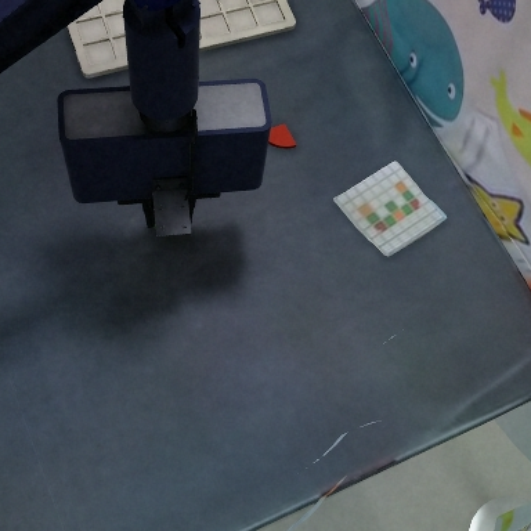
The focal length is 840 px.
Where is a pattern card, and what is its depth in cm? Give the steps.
Position in the image: (376, 205)
Endpoints: (365, 178), (417, 240)
Span in the image = sqrt((417 - 365)**2 + (240 - 178)**2) = 81 px
Real span ~ 7.7 cm
Distance from the camera = focal length * real span / span in the image = 840 * 7.7 / 81 = 79.9 cm
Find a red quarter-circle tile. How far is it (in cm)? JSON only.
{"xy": [275, 138], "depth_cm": 80.4}
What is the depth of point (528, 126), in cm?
72.3
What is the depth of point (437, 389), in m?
0.714
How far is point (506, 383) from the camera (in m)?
0.722
